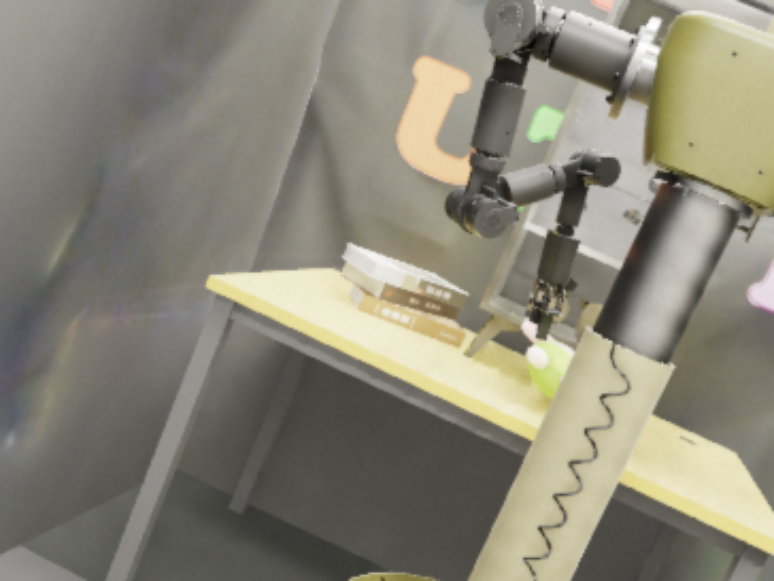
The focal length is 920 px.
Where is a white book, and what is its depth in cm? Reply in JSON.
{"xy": [394, 269], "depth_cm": 207.4}
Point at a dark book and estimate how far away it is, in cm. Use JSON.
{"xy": [413, 299], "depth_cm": 215.3}
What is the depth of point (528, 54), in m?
1.55
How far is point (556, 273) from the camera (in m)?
1.80
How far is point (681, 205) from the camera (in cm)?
142.5
